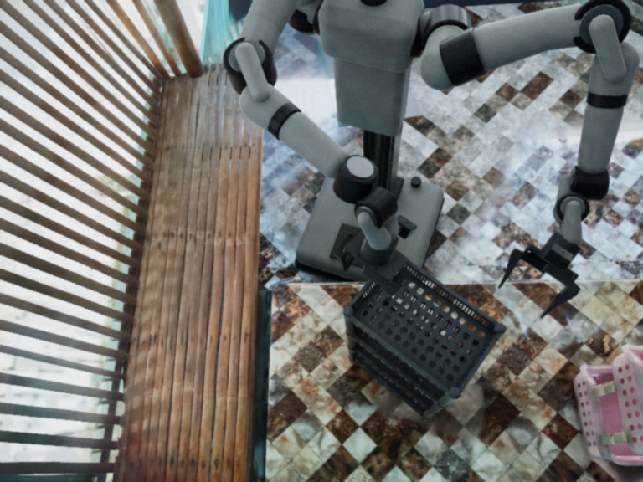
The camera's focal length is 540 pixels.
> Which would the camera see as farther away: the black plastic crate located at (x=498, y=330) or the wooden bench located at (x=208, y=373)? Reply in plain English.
Out of the black plastic crate located at (x=498, y=330) and the wooden bench located at (x=208, y=373), the one further from the camera is the wooden bench.
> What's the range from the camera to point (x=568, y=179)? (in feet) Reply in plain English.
From where the picture was taken, point (x=568, y=179) is about 3.4 ft away.
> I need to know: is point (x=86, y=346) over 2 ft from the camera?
Yes
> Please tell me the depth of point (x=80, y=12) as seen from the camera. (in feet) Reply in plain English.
Measured from the camera, point (x=80, y=12) is 5.1 ft away.
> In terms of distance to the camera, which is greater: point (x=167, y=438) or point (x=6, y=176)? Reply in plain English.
In terms of distance to the camera, between point (x=167, y=438) and point (x=6, y=176) the larger belongs to point (x=167, y=438).
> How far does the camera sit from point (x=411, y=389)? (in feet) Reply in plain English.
The depth of point (x=411, y=389) is 4.2 ft.
